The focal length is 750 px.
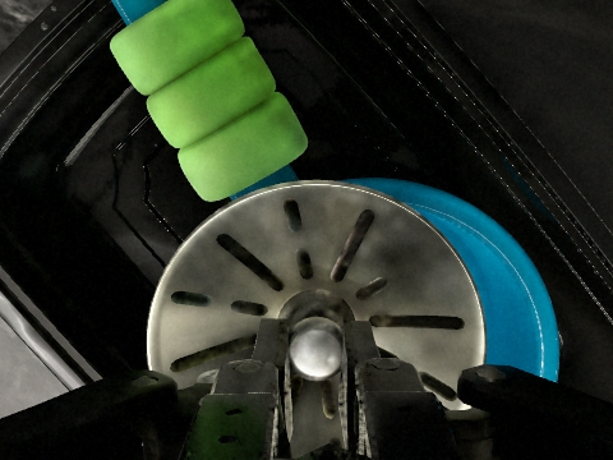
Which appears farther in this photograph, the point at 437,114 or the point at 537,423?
the point at 437,114

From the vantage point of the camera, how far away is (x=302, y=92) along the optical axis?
0.265 m

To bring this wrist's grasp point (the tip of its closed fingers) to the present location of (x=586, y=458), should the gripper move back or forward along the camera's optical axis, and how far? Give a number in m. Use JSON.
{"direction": "back", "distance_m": 0.072}

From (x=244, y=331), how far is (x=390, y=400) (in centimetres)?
8.4

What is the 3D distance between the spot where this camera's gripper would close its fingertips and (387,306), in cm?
2.3

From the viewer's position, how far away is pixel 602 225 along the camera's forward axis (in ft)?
0.733

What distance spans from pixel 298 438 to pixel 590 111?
0.159m

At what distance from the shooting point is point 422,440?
0.102 m

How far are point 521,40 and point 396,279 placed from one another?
0.398 feet

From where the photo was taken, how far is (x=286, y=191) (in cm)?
17.4

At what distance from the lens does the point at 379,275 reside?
18.9 cm

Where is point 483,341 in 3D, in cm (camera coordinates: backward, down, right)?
(-18.1, 2.7, 4.3)

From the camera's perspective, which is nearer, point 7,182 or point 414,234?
point 414,234

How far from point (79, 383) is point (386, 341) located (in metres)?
0.098

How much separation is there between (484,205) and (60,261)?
5.72 inches

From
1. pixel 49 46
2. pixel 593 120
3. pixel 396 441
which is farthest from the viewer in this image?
pixel 593 120

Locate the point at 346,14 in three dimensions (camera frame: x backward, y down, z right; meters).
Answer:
(-0.229, -0.066, 0.012)

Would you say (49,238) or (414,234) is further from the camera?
(49,238)

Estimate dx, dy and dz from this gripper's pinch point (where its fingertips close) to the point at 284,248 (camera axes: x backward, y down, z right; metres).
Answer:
(0.001, -0.028, -0.008)

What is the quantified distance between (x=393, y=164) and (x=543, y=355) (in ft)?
0.277

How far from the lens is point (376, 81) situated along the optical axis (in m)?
0.255

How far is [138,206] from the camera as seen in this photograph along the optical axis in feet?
0.889

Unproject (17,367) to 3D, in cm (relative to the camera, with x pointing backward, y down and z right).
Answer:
(-28.1, 5.1, -10.8)

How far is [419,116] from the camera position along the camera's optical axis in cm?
24.8

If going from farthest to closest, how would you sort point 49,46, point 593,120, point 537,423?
point 593,120 → point 49,46 → point 537,423

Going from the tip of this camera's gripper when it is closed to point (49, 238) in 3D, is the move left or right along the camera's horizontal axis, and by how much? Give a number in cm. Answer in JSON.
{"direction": "left", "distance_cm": 8.8}

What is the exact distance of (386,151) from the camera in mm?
268
